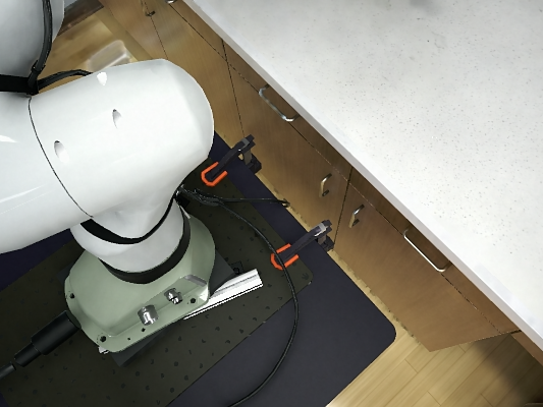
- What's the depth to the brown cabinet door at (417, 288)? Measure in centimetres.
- Approximately 115.9 centimetres.
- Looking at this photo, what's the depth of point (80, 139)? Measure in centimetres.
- Approximately 36.3 centimetres.
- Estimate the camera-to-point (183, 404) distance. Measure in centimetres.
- Approximately 70.1 centimetres.
